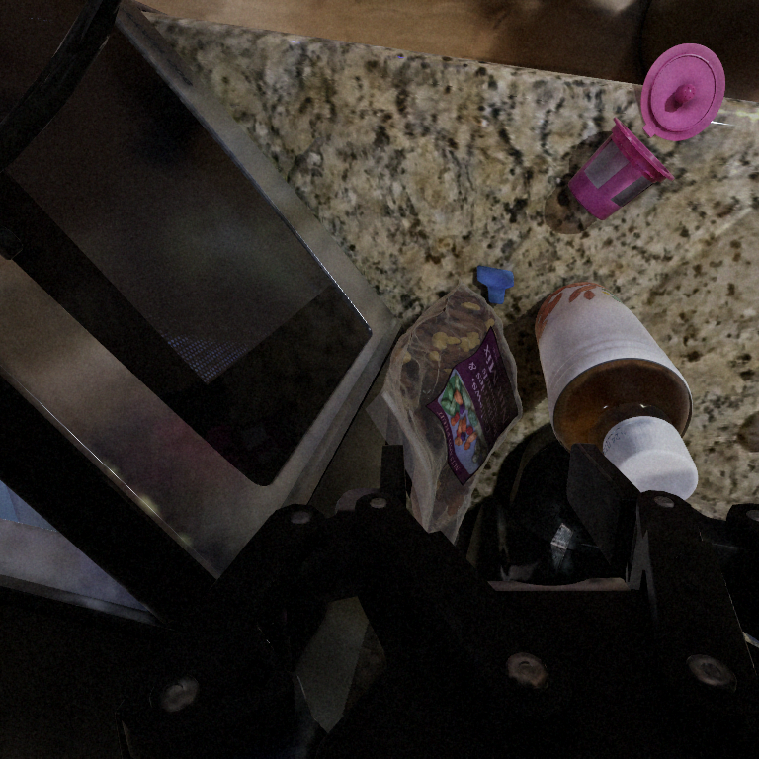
Are you pointing at the blue clip @ (x=497, y=281) closely enough that the miss is under 1 in?
Answer:
no
How far does the spot at pixel (x=132, y=311) sit to either side of the jaws? Answer in inches. A rough figure will do.
Answer:
left by 5 in
How far is the spot at pixel (x=470, y=148) displaced vertically from the end effector's aim, in the end effector frame? Answer in inches. A rough figure will do.
Answer:
up by 5 in
Along the approach vector, what's the offset from the TCP to the blue clip @ (x=497, y=281)? Answer in inches. A rough figure will do.
Answer:
8 in
